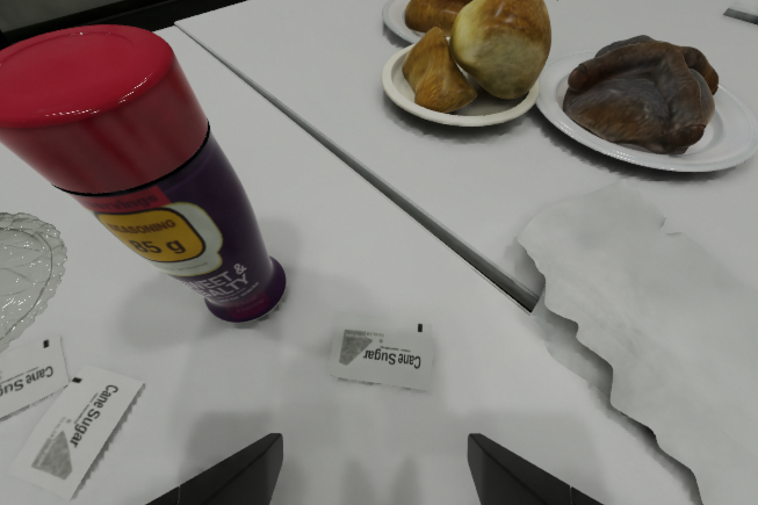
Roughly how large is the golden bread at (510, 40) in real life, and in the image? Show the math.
True size ≈ 7.7 cm
Endpoints: (471, 1), (541, 71)
Size in pixels = √((541 - 471)² + (71 - 1)²) = 99 px
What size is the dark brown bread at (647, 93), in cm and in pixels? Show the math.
True size ≈ 11.9 cm
Endpoints: (569, 74), (714, 110)
Size in pixels = √((714 - 569)² + (110 - 74)²) = 149 px
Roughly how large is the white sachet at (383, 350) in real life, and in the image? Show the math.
True size ≈ 5.6 cm
Endpoints: (333, 343), (432, 358)
Size in pixels = √((432 - 333)² + (358 - 343)²) = 100 px
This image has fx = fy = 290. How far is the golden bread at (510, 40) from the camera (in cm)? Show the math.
Depth = focal length · true size / size in pixels = 290 · 7.7 / 99 = 22.6 cm
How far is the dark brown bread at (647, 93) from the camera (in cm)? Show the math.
Depth = focal length · true size / size in pixels = 290 · 11.9 / 149 = 23.2 cm
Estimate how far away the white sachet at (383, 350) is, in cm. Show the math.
Depth = focal length · true size / size in pixels = 290 · 5.6 / 100 = 16.2 cm
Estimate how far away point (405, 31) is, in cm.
32.8
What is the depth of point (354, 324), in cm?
16.6
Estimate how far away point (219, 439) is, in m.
0.140
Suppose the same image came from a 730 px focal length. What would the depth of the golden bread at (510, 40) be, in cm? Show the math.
Depth = focal length · true size / size in pixels = 730 · 7.7 / 99 = 56.8 cm
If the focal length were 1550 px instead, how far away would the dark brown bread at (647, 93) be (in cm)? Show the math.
Depth = focal length · true size / size in pixels = 1550 · 11.9 / 149 = 123.8 cm
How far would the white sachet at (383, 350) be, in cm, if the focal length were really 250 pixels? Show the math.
Depth = focal length · true size / size in pixels = 250 · 5.6 / 100 = 14.0 cm
